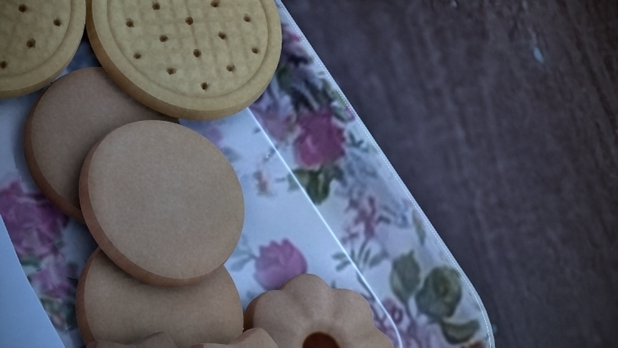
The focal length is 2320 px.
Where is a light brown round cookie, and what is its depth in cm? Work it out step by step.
Position in the image: (135, 195)
Opposite edges: (99, 139), (224, 264)
Span in the image = √((224 - 99)² + (264 - 139)²) = 177 px
Physical span ≈ 4.3 cm
Depth = focal length · physical span / span in the image = 2320 · 4.3 / 177 = 56.4 cm
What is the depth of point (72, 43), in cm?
57.2
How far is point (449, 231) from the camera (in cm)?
61.8
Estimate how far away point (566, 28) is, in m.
0.665
